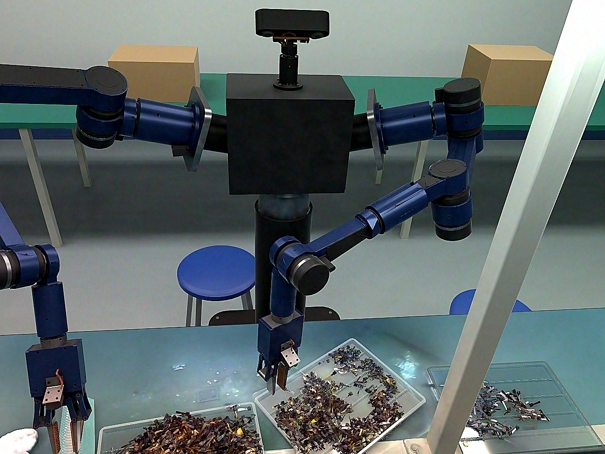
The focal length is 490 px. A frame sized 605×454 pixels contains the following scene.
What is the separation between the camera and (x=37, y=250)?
0.80 meters

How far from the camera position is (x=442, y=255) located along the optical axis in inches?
111.13

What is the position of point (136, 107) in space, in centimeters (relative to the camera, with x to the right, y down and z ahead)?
(-36.6, -26.3, 107.0)

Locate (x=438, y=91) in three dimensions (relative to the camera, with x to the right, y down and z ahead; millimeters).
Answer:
(317, -316, 1131)

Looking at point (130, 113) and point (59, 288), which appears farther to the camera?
point (130, 113)

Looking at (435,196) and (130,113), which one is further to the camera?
(130,113)

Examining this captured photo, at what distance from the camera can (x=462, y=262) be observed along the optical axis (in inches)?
109.30

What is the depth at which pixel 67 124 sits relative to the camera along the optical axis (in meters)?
2.27

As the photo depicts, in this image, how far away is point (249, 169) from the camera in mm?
1154

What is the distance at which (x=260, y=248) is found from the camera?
1.34m

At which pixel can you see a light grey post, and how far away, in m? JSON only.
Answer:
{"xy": [543, 150], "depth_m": 0.599}

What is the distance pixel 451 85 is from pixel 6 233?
959mm

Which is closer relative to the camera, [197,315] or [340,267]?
[197,315]

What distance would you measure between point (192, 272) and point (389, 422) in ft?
3.48

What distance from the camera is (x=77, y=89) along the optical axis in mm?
944

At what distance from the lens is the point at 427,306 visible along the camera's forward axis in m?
2.46

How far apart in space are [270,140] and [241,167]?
3.72 inches

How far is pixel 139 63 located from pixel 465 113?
73.01 inches
